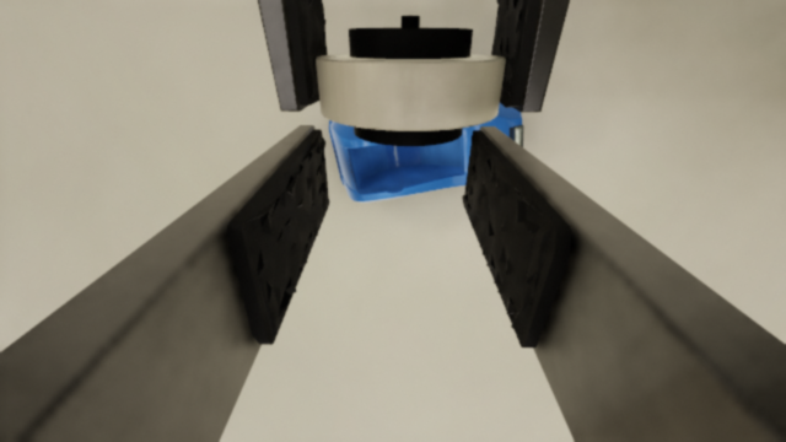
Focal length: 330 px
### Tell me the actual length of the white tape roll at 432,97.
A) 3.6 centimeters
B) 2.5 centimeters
A)

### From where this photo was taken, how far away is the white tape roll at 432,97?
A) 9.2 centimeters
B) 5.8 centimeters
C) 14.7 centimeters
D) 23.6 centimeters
B)

